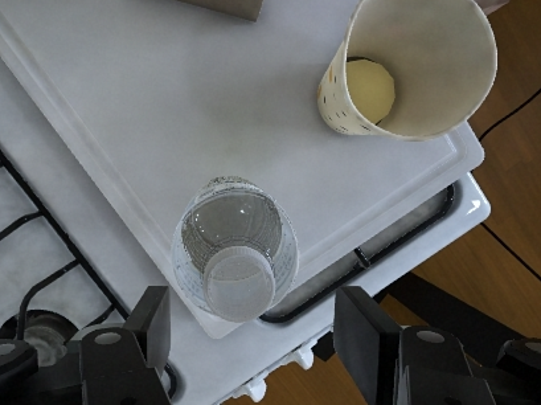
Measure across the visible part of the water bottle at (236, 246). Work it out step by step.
Physical size ≈ 6.0 cm
Edge pixels: (170, 246), (298, 246)
Size in the image = 298 - 170 = 128 px
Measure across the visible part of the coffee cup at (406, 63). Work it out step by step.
Physical size ≈ 10.0 cm
Edge pixels: (345, 35), (484, 99)
Size in the image = sqrt((484 - 345)^2 + (99 - 35)^2) = 153 px
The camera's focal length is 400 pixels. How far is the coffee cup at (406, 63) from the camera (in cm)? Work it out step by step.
Depth = focal length * physical size / size in the image = 400 * 10.0 / 153 = 26.1 cm
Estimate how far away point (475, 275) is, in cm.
137.7
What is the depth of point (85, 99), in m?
0.33
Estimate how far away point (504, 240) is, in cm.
135.7
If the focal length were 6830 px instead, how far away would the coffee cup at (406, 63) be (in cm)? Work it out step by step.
Depth = focal length * physical size / size in the image = 6830 * 10.0 / 153 = 446.4 cm
